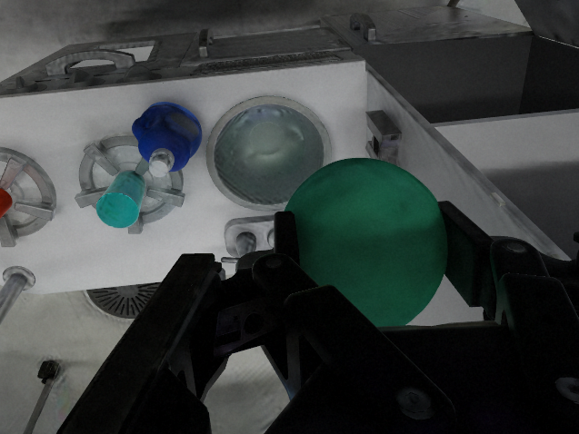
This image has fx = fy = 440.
1. Before grasping the teal cup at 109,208, should you move the gripper right?
No
2. How far forward, along the gripper's axis, is the blue bottle at 174,129 from the tips of the jaws (mm)? Tell me briefly.
309 mm from the fingertips.
3. What forward advance puts the fingertips level with the teal cup (mm)? Tell me briefly.
That'd be 343 mm.
4. What lateral correction lines the TCP up with the blue bottle at 174,129 (mm)? Tell me briefly.
136 mm left, more or less.
